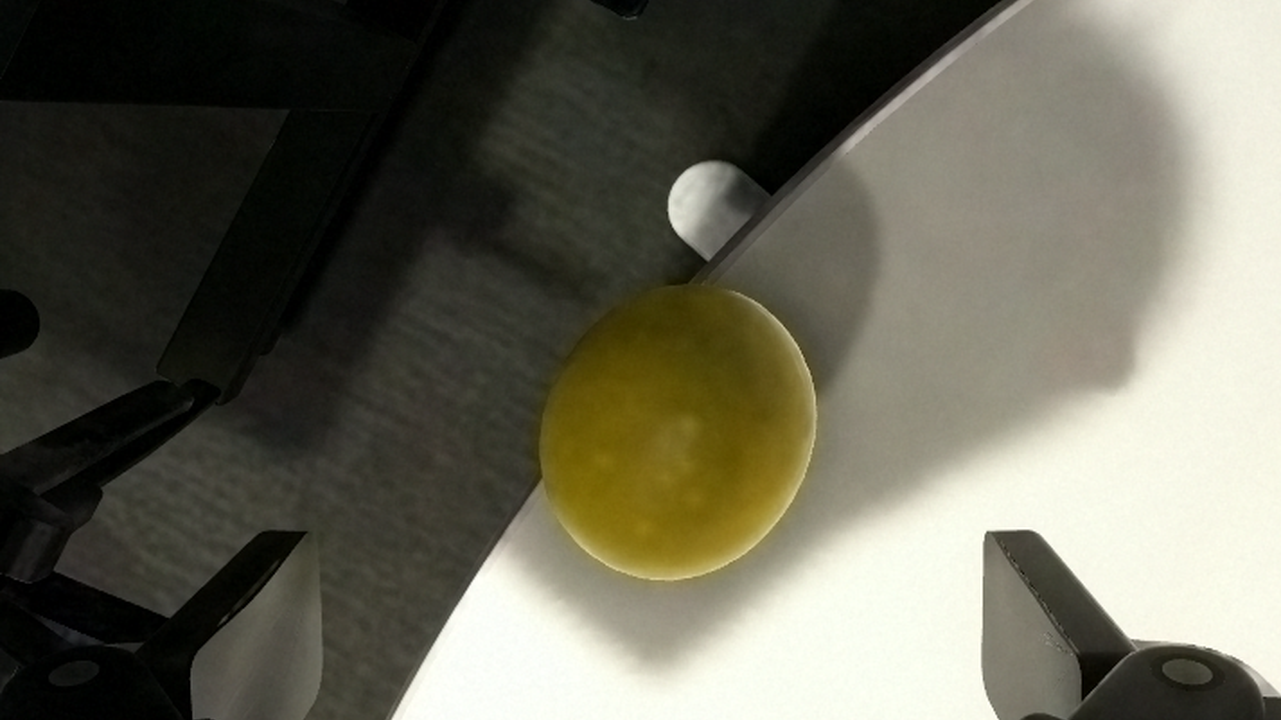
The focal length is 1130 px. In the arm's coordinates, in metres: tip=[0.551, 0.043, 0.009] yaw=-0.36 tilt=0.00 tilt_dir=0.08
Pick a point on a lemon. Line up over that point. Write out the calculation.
Lemon: at (732, 408)
Going straight down, the gripper lands at: (661, 463)
Error right in the picture: about 0.014 m
Error up in the picture: about 0.009 m
Picture right, in the arm's axes = (cos(yaw), sin(yaw)) = (cos(-0.36), sin(-0.36)) = (0.936, -0.352)
Picture up, in the arm's axes = (-sin(yaw), cos(yaw)) = (0.352, 0.936)
Move = error right * picture right + error up * picture up = 0.014 * (0.936, -0.352) + 0.009 * (0.352, 0.936) = (0.016, 0.003) m
Goal = tip + move = (0.551, 0.043) + (0.016, 0.003) = (0.567, 0.046) m
Length of the move = sqrt(0.016^2 + 0.003^2) = 0.016 m
Lined up already (within 0.02 m)? 0.016 < 0.02, so yes
